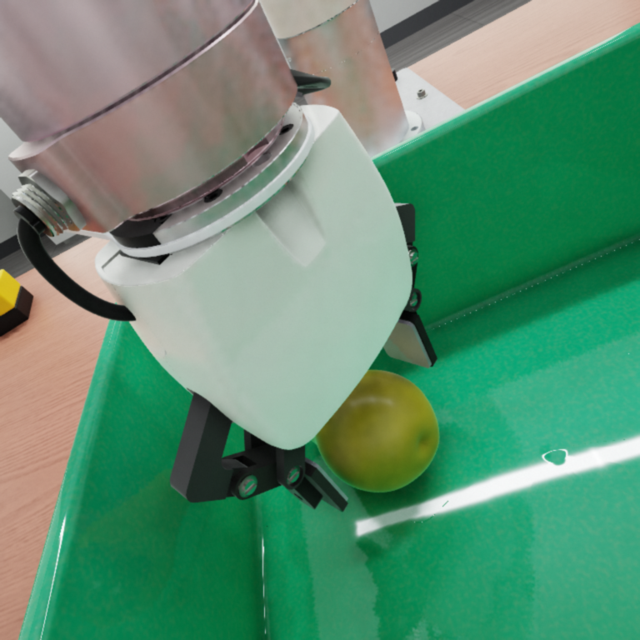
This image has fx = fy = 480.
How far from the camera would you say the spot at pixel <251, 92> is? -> Its depth is about 12.3 cm.
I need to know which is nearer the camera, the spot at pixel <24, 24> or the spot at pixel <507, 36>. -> The spot at pixel <24, 24> sits closer.
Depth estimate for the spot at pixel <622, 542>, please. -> Close to 21.3 cm.
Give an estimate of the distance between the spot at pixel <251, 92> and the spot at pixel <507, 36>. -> Best guess: 66.3 cm.
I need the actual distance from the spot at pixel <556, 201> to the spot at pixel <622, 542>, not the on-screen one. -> Best guess: 19.8 cm.
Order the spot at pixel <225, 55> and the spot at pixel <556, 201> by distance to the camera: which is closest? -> The spot at pixel <225, 55> is closer to the camera.
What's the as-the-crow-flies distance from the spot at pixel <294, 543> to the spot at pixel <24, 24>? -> I'd say 26.5 cm.
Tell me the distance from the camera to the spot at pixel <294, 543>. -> I'd say 27.8 cm.
